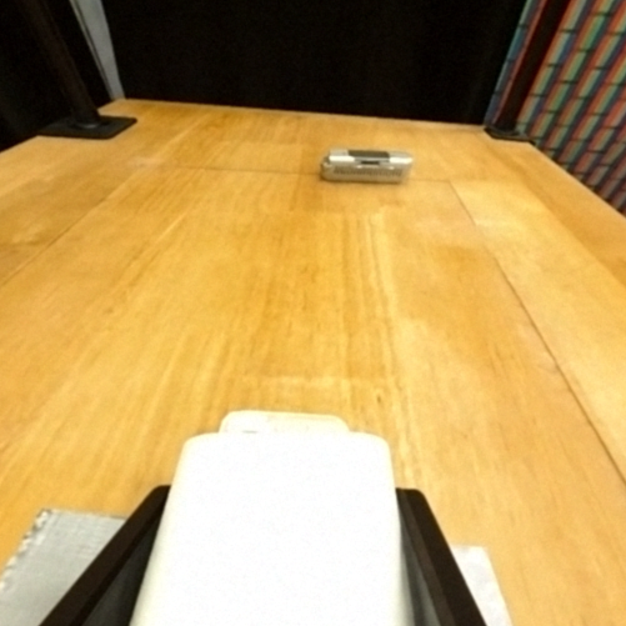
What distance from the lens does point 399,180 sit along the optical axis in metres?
0.267

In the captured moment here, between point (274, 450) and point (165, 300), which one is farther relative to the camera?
point (165, 300)

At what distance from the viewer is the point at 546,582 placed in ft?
0.339

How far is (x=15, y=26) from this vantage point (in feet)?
1.010

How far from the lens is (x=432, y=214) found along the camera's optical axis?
0.240m

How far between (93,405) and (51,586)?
56 mm

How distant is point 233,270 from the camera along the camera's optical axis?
19.1 cm

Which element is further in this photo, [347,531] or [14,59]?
[14,59]

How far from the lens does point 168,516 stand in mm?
56

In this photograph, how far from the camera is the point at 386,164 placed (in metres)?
0.255

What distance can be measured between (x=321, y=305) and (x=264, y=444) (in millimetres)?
119

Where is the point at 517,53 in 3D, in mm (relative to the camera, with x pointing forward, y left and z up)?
(405, -334, 429)

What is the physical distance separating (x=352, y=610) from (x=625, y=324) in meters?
0.219

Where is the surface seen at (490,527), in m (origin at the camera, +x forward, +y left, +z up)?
(0.111, -0.062, -0.070)

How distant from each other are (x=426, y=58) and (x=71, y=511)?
0.582m

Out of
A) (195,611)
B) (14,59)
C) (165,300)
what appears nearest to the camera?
(195,611)

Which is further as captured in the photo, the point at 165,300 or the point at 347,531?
the point at 165,300

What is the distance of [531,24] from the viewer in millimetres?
377

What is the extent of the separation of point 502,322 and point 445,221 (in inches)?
4.16

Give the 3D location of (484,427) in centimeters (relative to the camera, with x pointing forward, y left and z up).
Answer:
(13.2, -7.4, -4.4)

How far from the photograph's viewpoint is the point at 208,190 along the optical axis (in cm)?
25.6

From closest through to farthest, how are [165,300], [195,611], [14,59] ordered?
[195,611] → [165,300] → [14,59]

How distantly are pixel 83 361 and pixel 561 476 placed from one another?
0.687 ft
